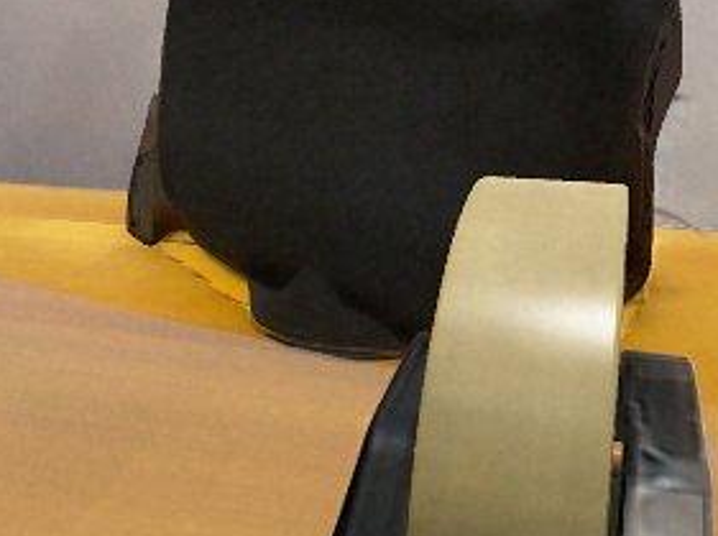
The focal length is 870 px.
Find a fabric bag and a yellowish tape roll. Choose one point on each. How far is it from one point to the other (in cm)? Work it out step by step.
Fabric bag: at (328, 182), depth ≈ 33.2 cm
Yellowish tape roll: at (558, 241), depth ≈ 11.9 cm
Difference across the image ≈ 4.3 cm
Depth difference = 33.2 − 11.9 = 21.3 cm
Total distance = √(difference across the image² + depth difference²) = √(4.3² + 21.3²) = 21.7 cm
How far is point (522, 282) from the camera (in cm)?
11.5
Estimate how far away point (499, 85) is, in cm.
30.7
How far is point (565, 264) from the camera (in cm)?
11.6
